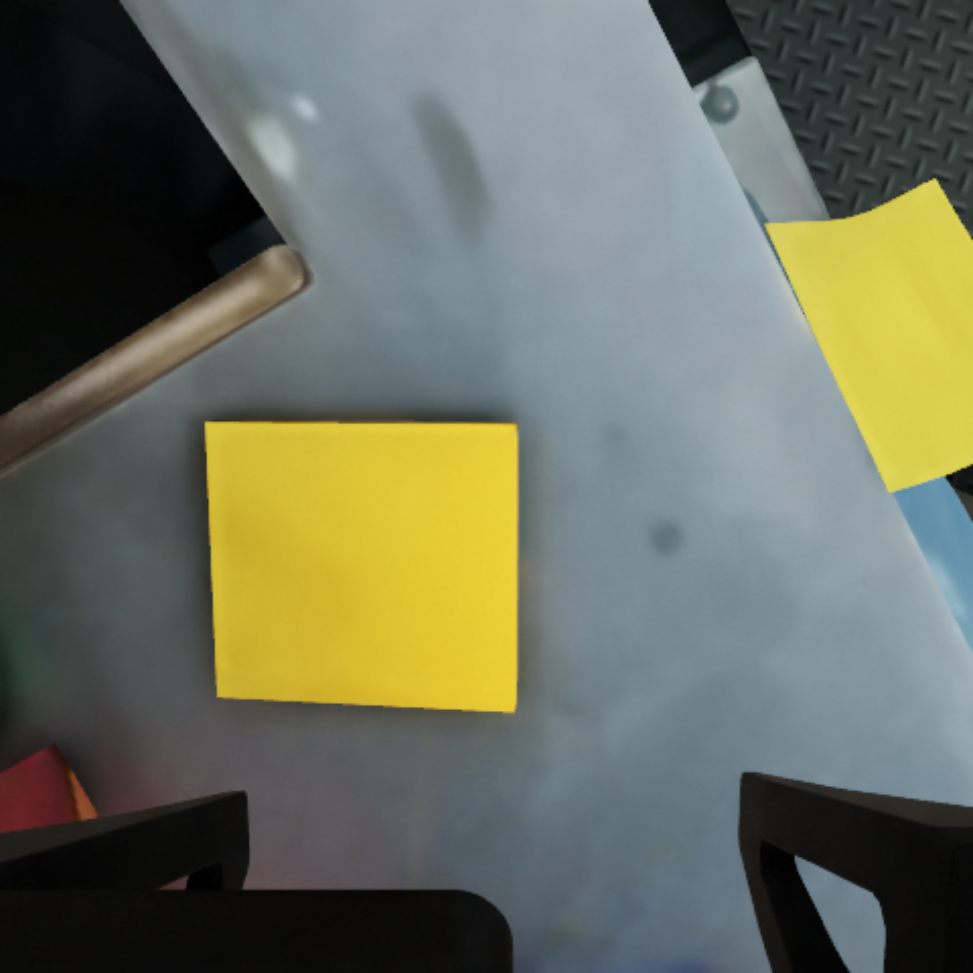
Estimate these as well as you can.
the point at column 607, row 921 lateral side relative to the gripper: Right.
axial distance tip to the point at column 21, row 599: 0.102 m.
gripper translation to the point at column 953, row 647: 0.118 m to the right, 0.006 m up, 0.077 m forward.
pre-approach fingertip alignment for the point at column 21, row 599: 0.139 m to the left, 0.012 m up.
